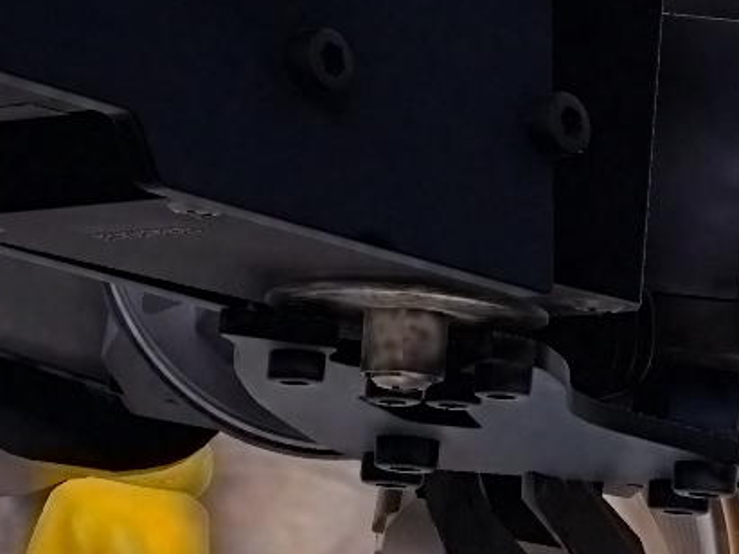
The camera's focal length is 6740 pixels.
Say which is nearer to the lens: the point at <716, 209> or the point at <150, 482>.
the point at <716, 209>
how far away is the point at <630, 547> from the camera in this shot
55.5 centimeters
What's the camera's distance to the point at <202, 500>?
71.1 centimeters
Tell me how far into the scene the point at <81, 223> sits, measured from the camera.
46.8 centimeters
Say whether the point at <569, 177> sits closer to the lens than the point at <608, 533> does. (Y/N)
Y
